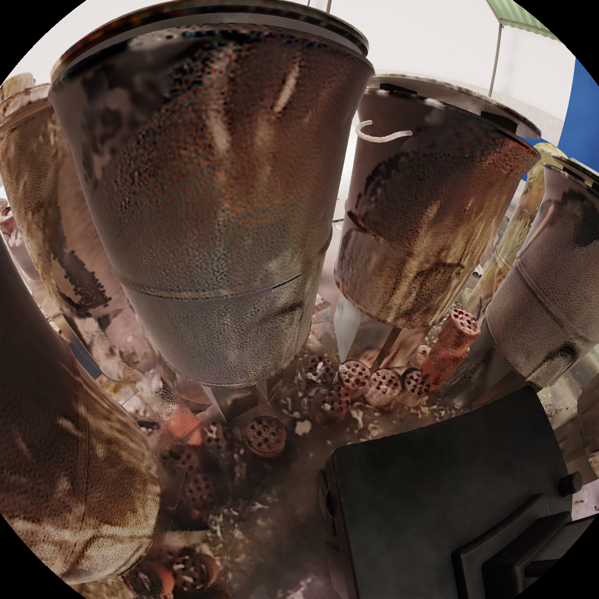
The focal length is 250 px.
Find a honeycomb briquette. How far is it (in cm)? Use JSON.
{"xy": [315, 378], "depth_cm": 69.6}
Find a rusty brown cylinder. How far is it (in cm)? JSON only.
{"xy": [393, 234], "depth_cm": 44.0}
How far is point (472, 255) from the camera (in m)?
0.419
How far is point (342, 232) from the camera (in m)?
0.600
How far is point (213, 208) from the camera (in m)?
0.191
